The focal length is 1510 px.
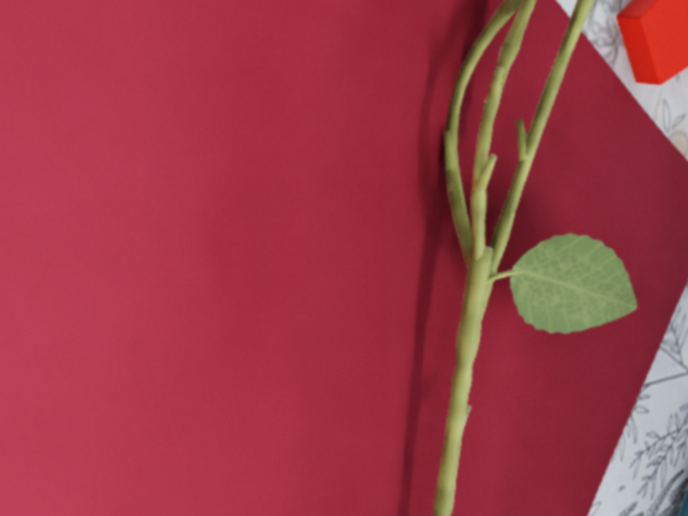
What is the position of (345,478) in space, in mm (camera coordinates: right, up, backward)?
(0, -56, -380)

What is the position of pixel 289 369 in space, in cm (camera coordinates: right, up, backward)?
(-1.3, -2.7, -35.8)

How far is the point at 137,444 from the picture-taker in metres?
0.325

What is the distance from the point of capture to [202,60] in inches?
12.64

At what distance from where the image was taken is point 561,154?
426 millimetres

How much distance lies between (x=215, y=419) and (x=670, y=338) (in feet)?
0.662

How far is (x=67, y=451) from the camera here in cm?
31.1

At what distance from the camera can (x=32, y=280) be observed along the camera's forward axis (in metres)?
0.298

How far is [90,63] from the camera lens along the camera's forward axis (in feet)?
0.986

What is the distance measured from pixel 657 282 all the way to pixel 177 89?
21.1 centimetres

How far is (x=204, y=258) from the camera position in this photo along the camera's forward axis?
0.330 metres

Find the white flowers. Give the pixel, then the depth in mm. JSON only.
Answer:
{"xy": [591, 282], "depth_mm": 400}

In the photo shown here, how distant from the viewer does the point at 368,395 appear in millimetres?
381
